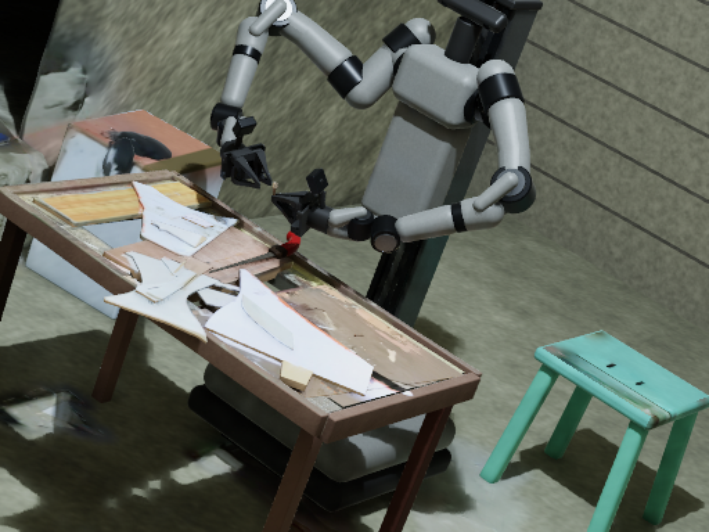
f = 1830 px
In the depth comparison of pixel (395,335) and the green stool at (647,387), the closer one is pixel (395,335).
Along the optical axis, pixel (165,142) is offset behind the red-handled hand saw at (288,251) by 2.9 feet.
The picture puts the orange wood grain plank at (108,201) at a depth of 12.9 feet.
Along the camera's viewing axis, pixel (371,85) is 13.6 feet out.
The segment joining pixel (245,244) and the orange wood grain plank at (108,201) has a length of 1.0 feet.
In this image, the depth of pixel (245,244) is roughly 13.0 feet.
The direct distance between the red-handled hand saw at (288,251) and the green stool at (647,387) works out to 3.6 feet.
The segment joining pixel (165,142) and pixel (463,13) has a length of 3.7 feet.
